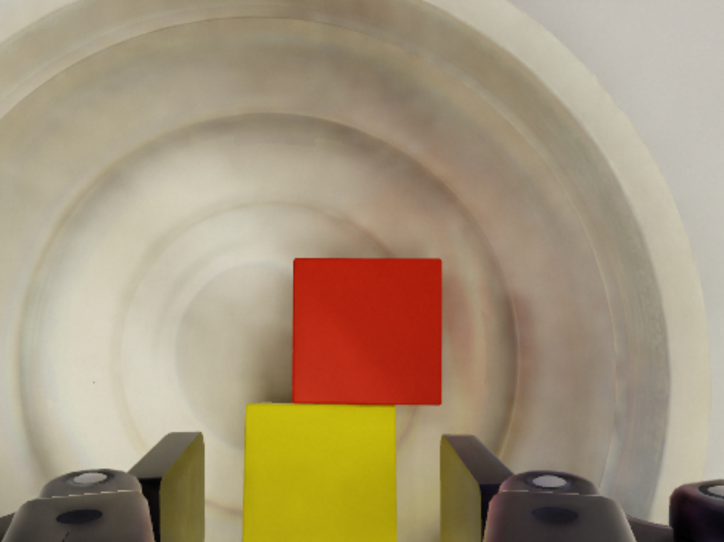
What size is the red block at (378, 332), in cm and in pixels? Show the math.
Physical size ≈ 2.9 cm
Endpoints: (293, 332), (441, 332)
Apparent size = 441 − 293 = 148 px
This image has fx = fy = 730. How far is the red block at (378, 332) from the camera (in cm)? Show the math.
Distance from the camera = focal length × physical size / apparent size = 730 × 2.9 / 148 = 14.3 cm
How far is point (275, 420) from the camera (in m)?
0.14
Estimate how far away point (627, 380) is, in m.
0.13
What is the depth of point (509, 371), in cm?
16.7
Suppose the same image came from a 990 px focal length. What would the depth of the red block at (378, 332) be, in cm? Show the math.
Distance from the camera = focal length × physical size / apparent size = 990 × 2.9 / 148 = 19.4 cm
